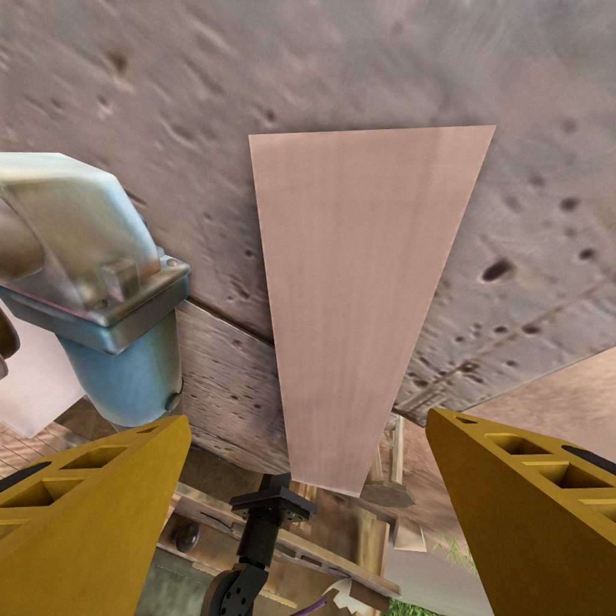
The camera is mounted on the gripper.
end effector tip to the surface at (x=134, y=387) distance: 129 millimeters
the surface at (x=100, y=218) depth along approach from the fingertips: 31 millimeters
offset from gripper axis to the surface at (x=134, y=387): left: 116 millimeters, then down: 26 millimeters
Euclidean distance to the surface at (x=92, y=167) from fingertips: 140 millimeters
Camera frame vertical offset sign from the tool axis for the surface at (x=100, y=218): up
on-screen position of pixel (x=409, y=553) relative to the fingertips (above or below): below
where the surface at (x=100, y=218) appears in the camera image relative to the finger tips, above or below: above
